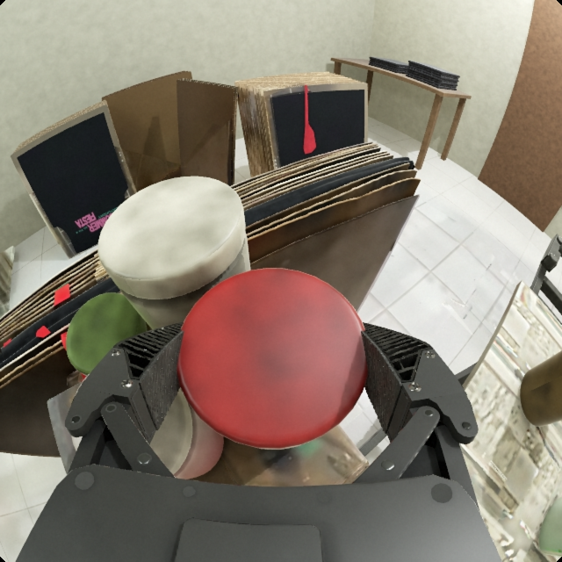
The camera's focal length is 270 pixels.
range delta the point at <355, 120> minus the point at <28, 299>	91 centimeters.
the point at <428, 205> depth estimate	173 centimeters.
the jar located at <307, 362> range from camera	12 centimeters.
range to the point at <46, 217>	117 centimeters.
estimated depth of the point at <285, 121>	102 centimeters.
the point at <255, 190> vs the point at <74, 223> farther	The point at <74, 223>.
the point at <255, 190> ↔ the point at <428, 205> distance	177 centimeters.
